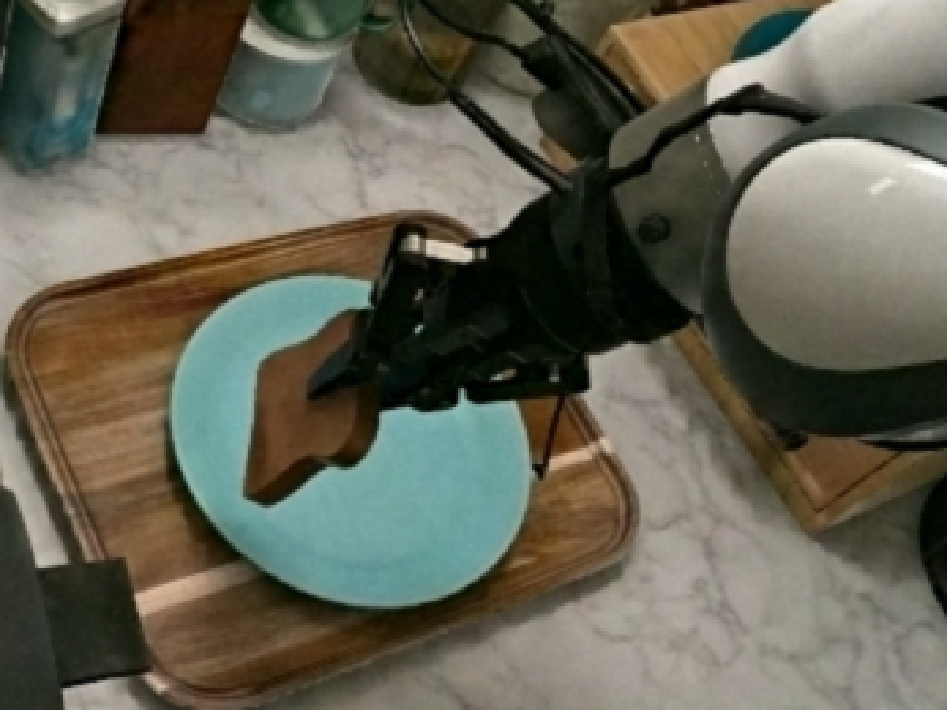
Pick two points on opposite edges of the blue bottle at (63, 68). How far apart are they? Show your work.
Physical span ≈ 7.1 cm
Opposite edges: (3, 57), (106, 76)
Apparent span = √((106 − 3)² + (76 − 57)²) = 105 px
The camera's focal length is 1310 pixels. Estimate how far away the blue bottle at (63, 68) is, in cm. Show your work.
Distance from the camera = focal length × physical span ÷ apparent span = 1310 × 7.1 ÷ 105 = 88.6 cm
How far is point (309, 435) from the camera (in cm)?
66.8
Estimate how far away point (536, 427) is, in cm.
94.8
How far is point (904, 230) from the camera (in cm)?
35.0
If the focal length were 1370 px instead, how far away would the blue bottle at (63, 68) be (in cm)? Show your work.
Distance from the camera = focal length × physical span ÷ apparent span = 1370 × 7.1 ÷ 105 = 92.6 cm
